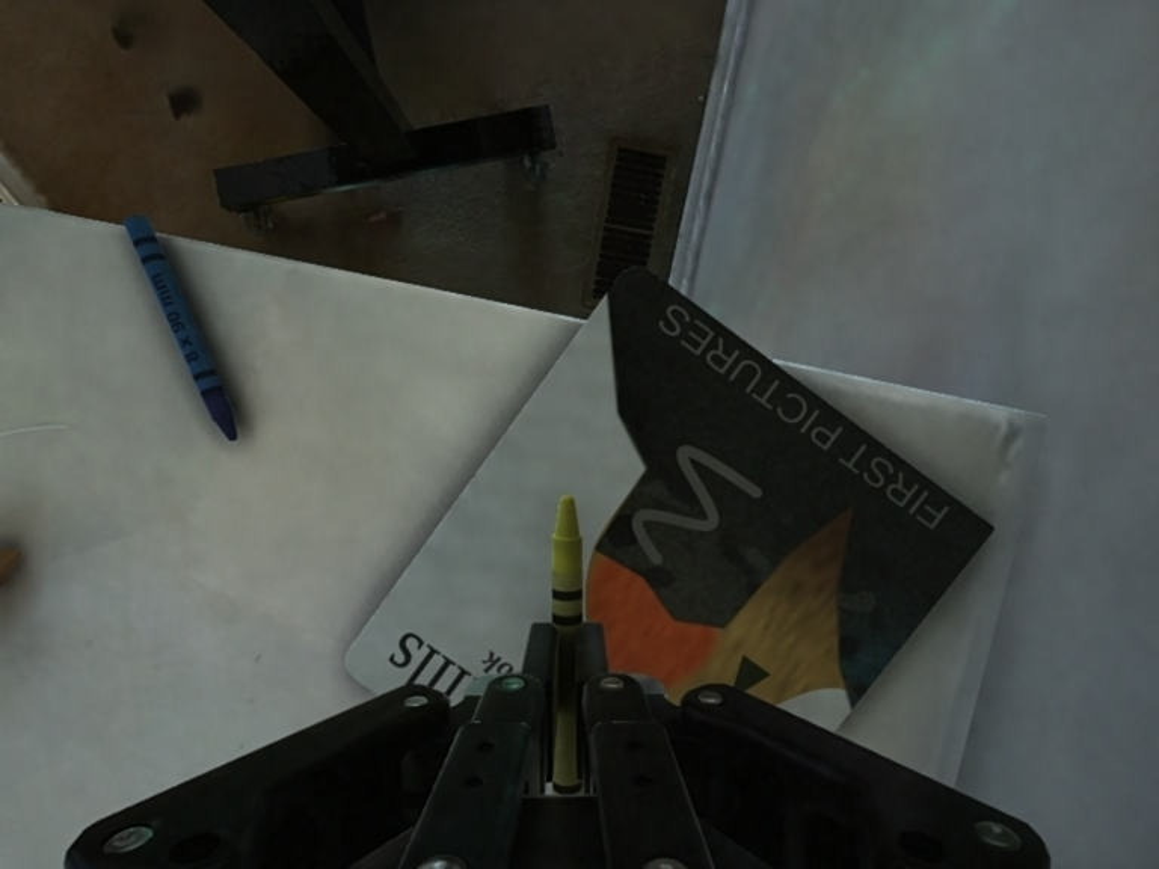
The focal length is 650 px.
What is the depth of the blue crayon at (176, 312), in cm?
22.6
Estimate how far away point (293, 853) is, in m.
0.11
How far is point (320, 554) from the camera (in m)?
0.25
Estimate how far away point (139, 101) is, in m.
1.29
